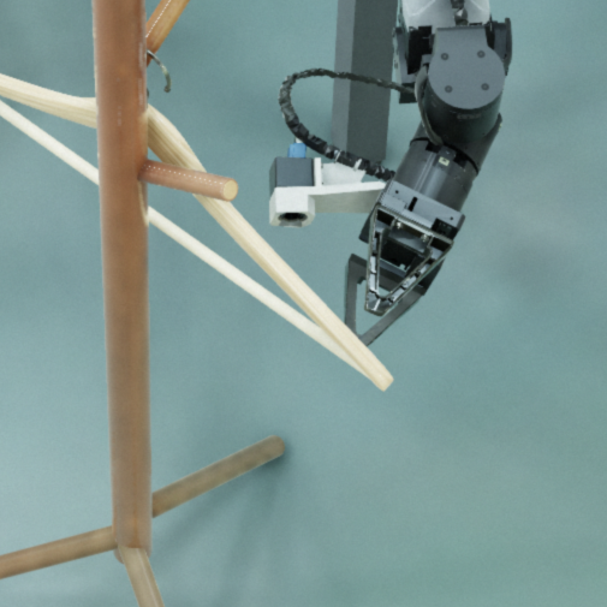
camera depth of the brown wooden coat stand at pixel (122, 42):
2.09 m
distance camera to point (51, 17):
3.32 m
estimated depth of the light wooden clothes hanger at pixel (226, 213):
2.25 m
point (540, 162) camera range:
3.24 m
